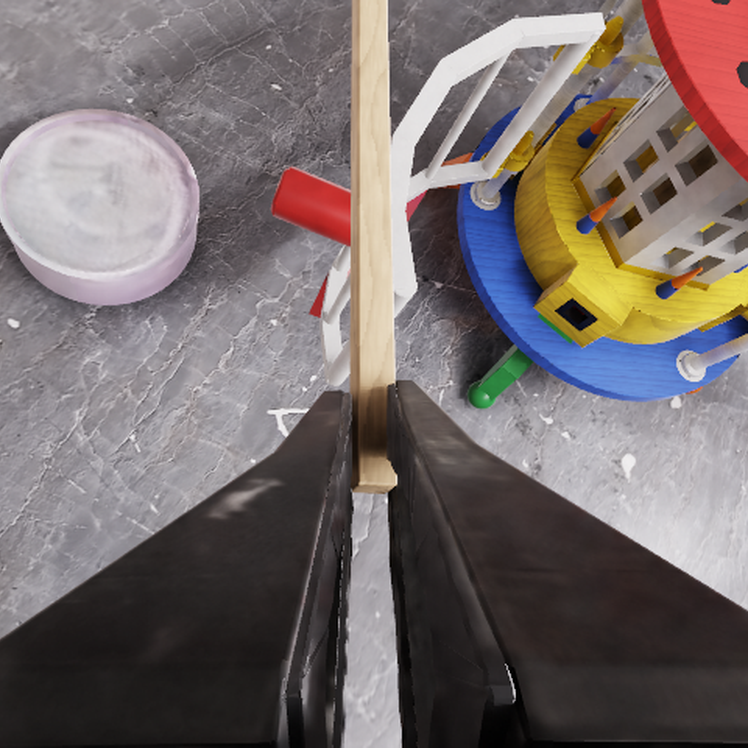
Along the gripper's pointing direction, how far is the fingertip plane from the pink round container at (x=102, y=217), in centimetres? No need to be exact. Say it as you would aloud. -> Twenty centimetres.
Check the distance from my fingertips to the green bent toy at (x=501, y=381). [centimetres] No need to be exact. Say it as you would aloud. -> Twenty-three centimetres.
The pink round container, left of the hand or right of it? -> Left.
